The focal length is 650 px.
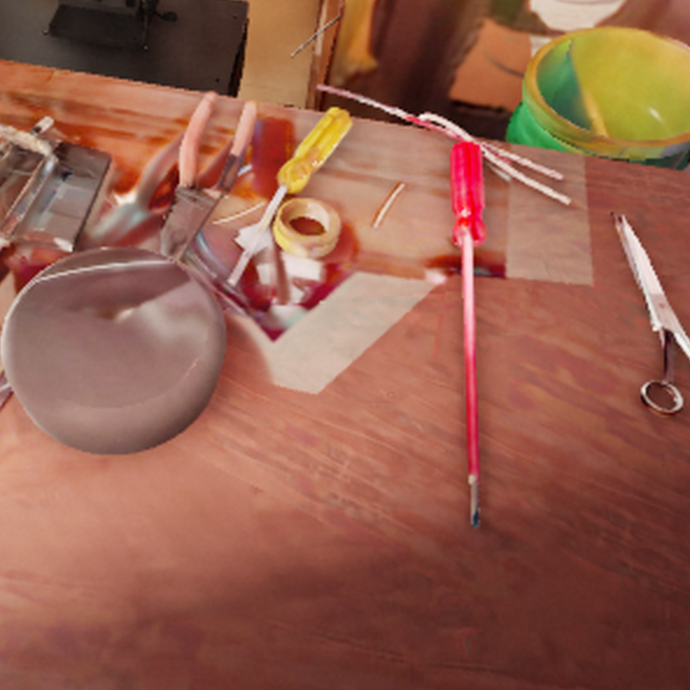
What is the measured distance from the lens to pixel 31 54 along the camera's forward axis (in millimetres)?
1021

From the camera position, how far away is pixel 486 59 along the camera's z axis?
1.060 m

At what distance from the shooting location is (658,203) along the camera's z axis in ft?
2.022

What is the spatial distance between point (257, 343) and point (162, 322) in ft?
0.280

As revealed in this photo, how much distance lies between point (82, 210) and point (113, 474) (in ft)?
0.695

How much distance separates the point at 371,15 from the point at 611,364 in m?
0.718

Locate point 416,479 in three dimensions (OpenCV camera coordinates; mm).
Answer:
(39, 83, 429)

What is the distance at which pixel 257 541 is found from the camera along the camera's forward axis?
0.384 m

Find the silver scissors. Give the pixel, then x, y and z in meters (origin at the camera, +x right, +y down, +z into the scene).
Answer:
[637,259], at (0.221, -0.069, 0.566)

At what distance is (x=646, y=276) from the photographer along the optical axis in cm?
55.8

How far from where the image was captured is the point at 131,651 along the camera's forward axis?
0.337 meters

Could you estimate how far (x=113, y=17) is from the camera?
3.586 ft

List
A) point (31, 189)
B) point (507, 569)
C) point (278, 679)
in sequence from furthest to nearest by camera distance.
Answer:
1. point (31, 189)
2. point (507, 569)
3. point (278, 679)

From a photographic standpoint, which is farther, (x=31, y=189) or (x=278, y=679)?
(x=31, y=189)

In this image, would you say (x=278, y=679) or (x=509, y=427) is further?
(x=509, y=427)

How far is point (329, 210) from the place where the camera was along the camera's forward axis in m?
0.510

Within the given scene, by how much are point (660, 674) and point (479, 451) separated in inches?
5.73

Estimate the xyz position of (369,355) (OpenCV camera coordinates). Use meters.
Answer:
(0.012, 0.006, 0.469)
